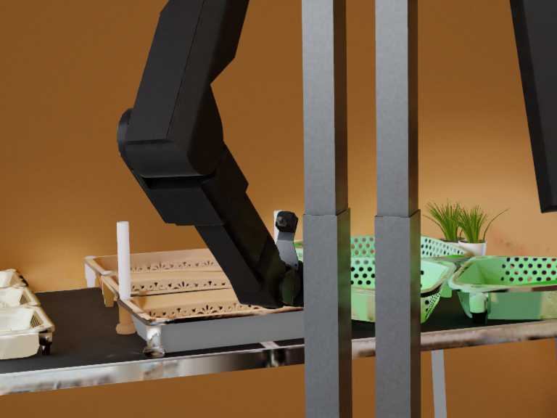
Q: Please compare the potted plant at [478, 248] and the green corner basket at [500, 297] and say which is nearer to the camera.
A: the green corner basket
B: the potted plant
A: A: the green corner basket
Q: If you measured from the camera, would the point at [546, 124] or the point at [130, 254] be closer?
A: the point at [546, 124]
B: the point at [130, 254]
A: A: the point at [546, 124]
Q: Does the camera see the point at [177, 115] from a shorter distance than the white tube at [125, 263]?
A: No
B: Yes
A: B: Yes
Q: distance from camera to the cream basket tray at [28, 300]?
A: 2.18 m
B: 4.34 m
C: 0.55 m
D: 1.10 m
A: A: 2.18 m
